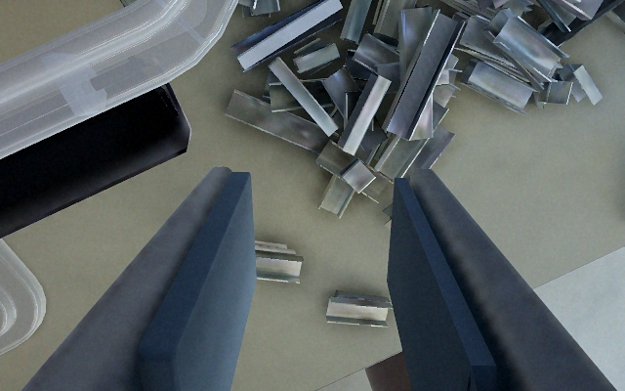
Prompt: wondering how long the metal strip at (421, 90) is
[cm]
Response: My estimate is 5.3 cm.

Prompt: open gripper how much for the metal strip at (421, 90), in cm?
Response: My estimate is 1.4 cm.

